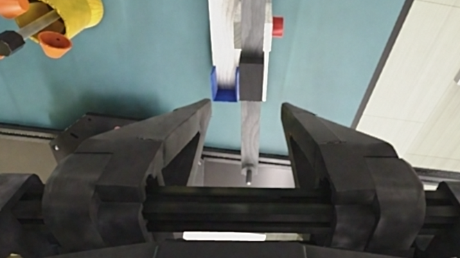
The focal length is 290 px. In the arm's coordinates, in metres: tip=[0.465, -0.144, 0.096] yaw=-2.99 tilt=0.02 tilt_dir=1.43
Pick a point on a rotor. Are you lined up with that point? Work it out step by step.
Rotor: at (8, 45)
Spot straight below the gripper: (248, 84)
Offset right in the image ≈ -0.178 m
Offset up in the image ≈ 0.002 m
Image right, in the arm's axes = (cos(yaw), sin(yaw)) = (cos(-2.99), sin(-2.99)) = (-0.989, -0.151)
Image up, in the arm's axes = (-sin(yaw), cos(yaw)) = (0.151, -0.989)
Move = offset right × image right + offset up × image up = -0.178 × (-0.989, -0.151) + 0.002 × (0.151, -0.989) = (0.176, 0.025) m
New position = tip + move = (0.465, -0.144) + (0.176, 0.025) = (0.641, -0.119) m
Distance to move = √(0.176² + 0.025²) = 0.178 m
Lined up (within 0.02 m)? 0.178 ≥ 0.02, so no
